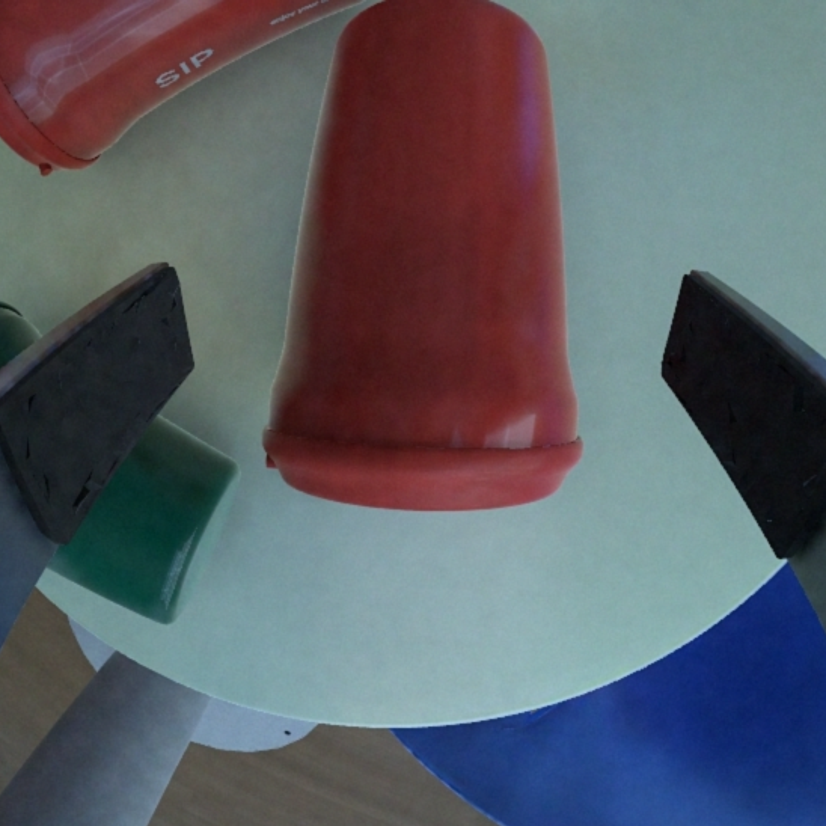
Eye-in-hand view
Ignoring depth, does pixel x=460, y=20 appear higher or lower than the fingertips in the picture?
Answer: Higher.
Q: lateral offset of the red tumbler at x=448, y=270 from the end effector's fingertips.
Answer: 0.4 cm right.
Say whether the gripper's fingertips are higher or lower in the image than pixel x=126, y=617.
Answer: Higher.
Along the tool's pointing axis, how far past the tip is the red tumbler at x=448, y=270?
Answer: About 1.5 cm.
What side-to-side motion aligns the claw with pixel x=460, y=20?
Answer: 0.8 cm right.
